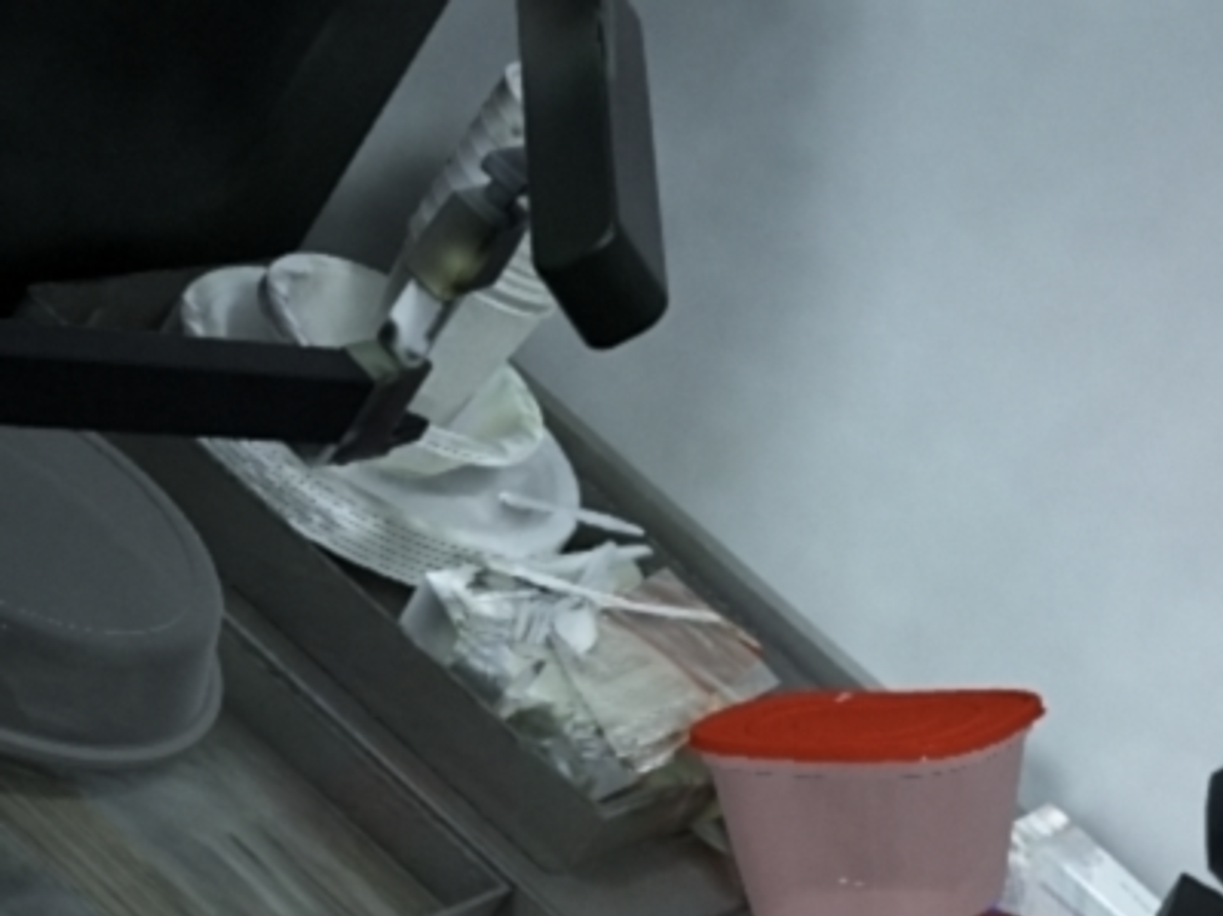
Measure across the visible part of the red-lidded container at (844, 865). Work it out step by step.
Real size: about 13.7 cm
Opposite edges: (735, 852), (1014, 826)
Size in pixels = sqrt((1014 - 735)^2 + (852 - 826)^2) = 280 px
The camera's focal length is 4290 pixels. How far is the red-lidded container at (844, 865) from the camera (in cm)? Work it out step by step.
Depth = focal length * real size / size in pixels = 4290 * 13.7 / 280 = 209.9 cm
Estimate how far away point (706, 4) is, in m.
2.198
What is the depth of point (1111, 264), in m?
2.145
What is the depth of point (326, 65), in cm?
216.9
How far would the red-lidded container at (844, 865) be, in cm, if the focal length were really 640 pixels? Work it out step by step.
Depth = focal length * real size / size in pixels = 640 * 13.7 / 280 = 31.3 cm
